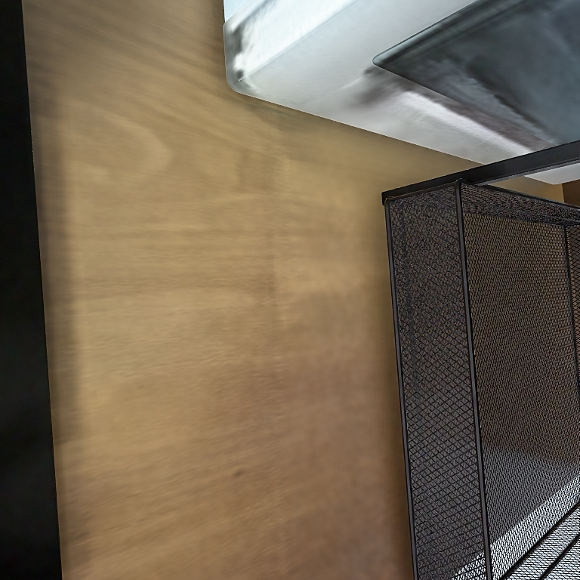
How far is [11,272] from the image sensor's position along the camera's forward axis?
162 mm

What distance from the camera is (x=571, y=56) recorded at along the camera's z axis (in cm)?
21.6

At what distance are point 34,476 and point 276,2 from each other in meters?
0.200

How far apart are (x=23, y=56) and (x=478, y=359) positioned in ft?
1.053

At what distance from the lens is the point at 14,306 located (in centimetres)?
16.1

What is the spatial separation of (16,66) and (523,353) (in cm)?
39.5

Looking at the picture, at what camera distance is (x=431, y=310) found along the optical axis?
10.59 inches

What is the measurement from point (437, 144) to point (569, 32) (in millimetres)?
136

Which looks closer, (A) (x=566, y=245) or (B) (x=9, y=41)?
(B) (x=9, y=41)

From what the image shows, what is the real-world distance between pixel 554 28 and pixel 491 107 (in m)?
0.079

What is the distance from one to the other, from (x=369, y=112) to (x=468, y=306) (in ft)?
0.387

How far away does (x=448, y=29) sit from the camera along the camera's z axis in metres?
0.186

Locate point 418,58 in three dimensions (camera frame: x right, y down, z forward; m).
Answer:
(0.055, -0.099, 0.207)

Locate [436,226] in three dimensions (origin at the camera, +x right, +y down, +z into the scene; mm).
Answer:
(81, -35, 265)

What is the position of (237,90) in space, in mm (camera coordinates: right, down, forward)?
(-25, -94, 226)

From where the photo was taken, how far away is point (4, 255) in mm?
161

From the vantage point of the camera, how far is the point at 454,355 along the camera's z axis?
26.0 centimetres

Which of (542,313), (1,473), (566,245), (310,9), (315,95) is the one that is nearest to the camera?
(1,473)

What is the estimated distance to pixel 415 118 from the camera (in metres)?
0.279

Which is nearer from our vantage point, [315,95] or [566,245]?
[315,95]

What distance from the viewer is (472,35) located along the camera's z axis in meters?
0.191

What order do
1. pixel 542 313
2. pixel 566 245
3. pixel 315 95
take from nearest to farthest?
pixel 315 95
pixel 542 313
pixel 566 245

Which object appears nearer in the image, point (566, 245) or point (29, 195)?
point (29, 195)
